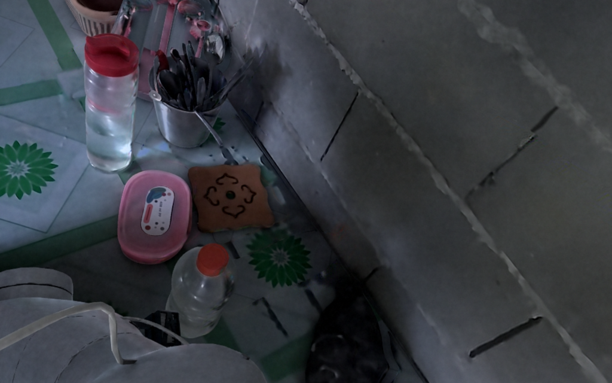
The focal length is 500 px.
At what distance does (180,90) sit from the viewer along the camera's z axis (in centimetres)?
84.5

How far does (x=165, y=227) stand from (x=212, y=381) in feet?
2.08

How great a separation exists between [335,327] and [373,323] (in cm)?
7.1

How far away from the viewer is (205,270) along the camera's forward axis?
622mm

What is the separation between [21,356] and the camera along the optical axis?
0.34 m

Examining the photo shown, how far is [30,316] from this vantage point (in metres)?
0.37

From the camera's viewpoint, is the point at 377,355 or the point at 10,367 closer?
the point at 10,367

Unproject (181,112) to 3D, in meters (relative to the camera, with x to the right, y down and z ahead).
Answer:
(-0.217, -0.137, 0.871)

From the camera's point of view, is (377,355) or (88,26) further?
(88,26)

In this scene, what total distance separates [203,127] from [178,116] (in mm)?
60

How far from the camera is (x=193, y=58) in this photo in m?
0.84

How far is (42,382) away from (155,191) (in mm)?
564

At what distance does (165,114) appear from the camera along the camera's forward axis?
89.4cm

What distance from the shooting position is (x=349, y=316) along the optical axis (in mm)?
858

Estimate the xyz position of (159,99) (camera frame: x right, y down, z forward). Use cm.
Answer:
(-25.1, -15.7, 85.2)

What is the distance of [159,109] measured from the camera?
894 mm

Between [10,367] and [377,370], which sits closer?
[10,367]

